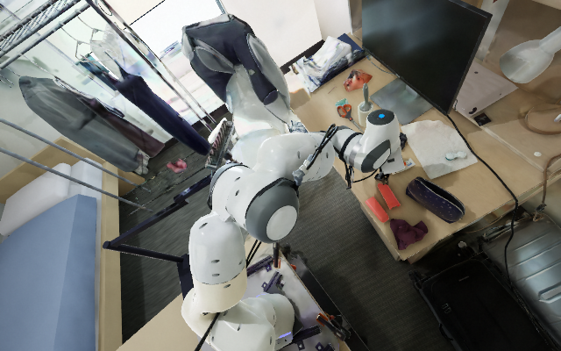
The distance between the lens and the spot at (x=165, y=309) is 107 centimeters.
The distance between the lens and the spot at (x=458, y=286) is 116 centimeters.
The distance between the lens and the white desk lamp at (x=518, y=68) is 71 centimeters.
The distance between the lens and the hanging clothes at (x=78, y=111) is 162 centimeters.
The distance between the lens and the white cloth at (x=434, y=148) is 97 centimeters.
